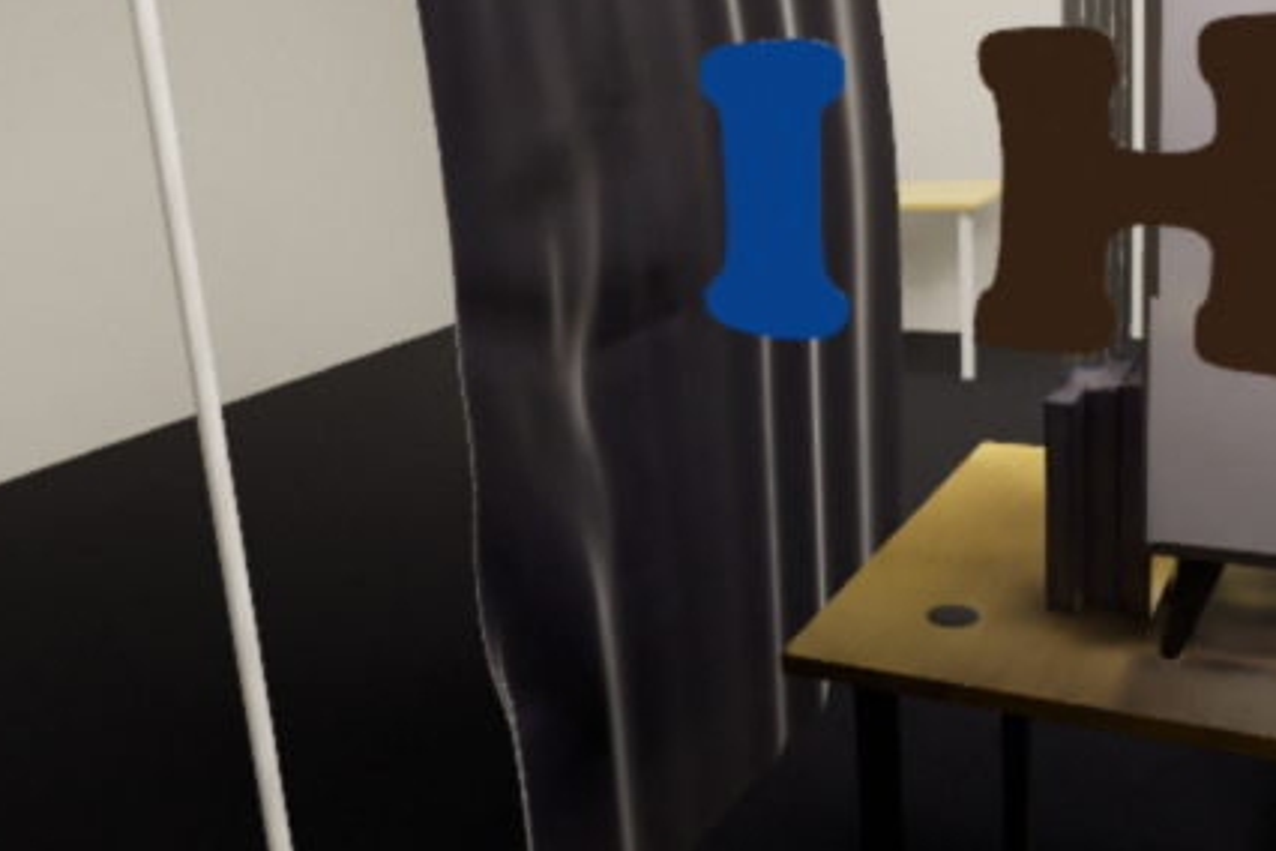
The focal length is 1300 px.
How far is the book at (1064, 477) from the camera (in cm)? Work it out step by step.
Physical size ~ 28.5 cm
Endpoints: (1055, 610), (1073, 368)
Size in the image = sqrt((1073 - 1055)**2 + (610 - 368)**2) = 243 px
Distance from the camera = focal length * physical size / size in the image = 1300 * 28.5 / 243 = 152.5 cm
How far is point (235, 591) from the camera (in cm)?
148.3
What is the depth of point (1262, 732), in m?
1.216
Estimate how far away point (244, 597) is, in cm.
148.9
